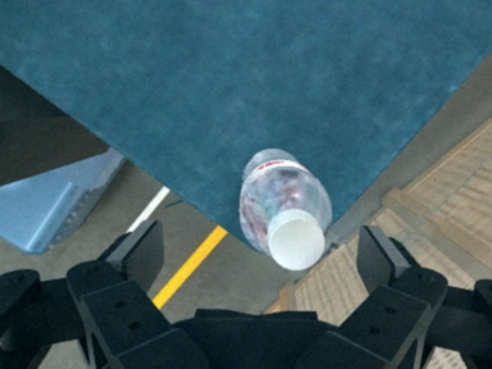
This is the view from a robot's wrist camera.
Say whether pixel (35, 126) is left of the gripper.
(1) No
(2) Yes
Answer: 2
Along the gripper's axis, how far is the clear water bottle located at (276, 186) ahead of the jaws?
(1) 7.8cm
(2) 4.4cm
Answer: 1
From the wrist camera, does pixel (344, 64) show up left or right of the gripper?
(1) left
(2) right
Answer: 2
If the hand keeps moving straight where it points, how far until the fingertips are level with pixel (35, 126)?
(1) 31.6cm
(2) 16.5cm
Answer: 1
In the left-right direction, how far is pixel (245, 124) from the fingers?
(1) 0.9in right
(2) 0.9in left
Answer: 2
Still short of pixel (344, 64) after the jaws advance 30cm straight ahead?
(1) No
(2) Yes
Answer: 1
